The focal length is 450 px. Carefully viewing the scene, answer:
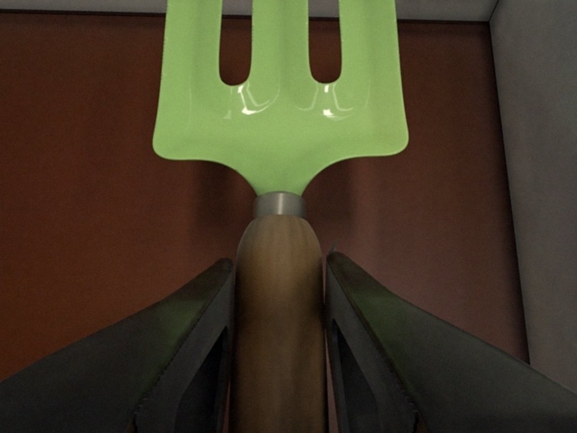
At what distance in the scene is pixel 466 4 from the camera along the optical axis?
0.235 metres

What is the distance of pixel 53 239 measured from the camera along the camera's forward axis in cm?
20.4

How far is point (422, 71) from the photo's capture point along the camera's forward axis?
0.762 feet

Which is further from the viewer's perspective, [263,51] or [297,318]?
[263,51]

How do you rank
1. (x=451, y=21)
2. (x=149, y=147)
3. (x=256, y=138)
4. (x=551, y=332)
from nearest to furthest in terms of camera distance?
(x=256, y=138)
(x=551, y=332)
(x=149, y=147)
(x=451, y=21)

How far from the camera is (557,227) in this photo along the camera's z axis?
0.159 metres

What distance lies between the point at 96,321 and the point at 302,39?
0.139 meters

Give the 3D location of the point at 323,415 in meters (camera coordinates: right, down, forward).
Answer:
(0.007, 0.041, 0.094)

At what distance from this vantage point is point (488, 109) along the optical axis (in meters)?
0.221

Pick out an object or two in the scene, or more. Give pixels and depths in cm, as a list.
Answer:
- green hand fork (253, 122): 13.2 cm

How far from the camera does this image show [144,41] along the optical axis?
24.9 cm

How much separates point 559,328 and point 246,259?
117 mm

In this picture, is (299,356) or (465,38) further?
(465,38)

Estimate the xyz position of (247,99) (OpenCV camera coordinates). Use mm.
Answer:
(-12, -34, 133)

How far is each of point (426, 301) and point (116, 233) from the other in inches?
5.46

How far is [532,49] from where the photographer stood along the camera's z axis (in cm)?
18.8

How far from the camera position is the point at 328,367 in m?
0.177

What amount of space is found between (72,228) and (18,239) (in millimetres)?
25
